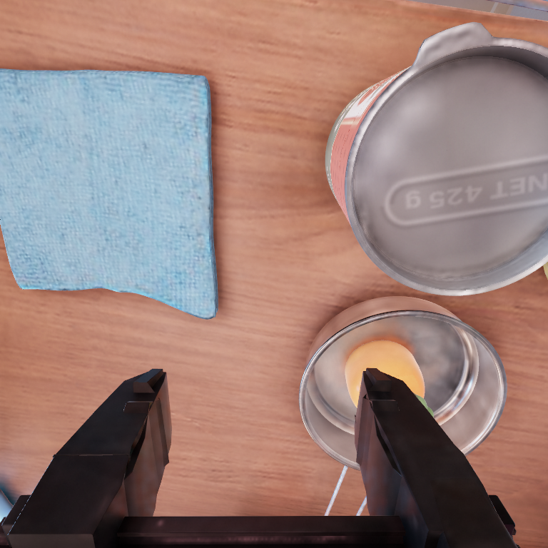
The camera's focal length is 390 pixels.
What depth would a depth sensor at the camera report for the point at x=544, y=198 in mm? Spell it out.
one hundred ten millimetres
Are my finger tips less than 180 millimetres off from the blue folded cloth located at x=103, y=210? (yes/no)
yes
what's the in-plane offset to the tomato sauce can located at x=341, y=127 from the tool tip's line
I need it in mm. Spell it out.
right by twenty-seven millimetres, up by seventy-three millimetres
